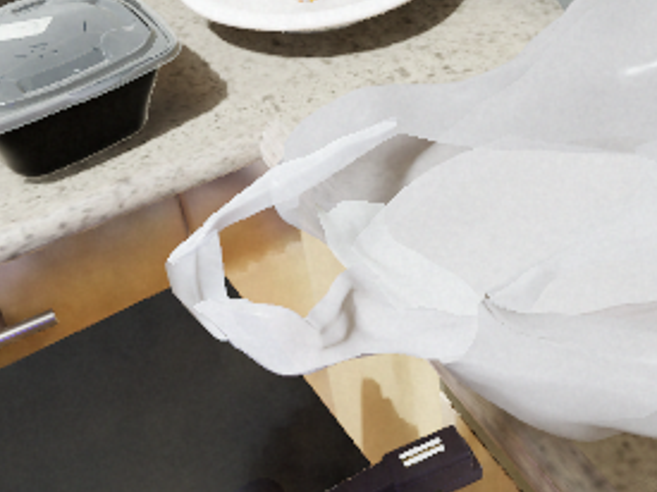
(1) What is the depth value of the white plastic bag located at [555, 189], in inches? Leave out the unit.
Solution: 21.5
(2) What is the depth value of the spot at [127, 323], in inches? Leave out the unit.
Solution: 20.7
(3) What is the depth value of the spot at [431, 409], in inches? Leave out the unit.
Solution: 24.4
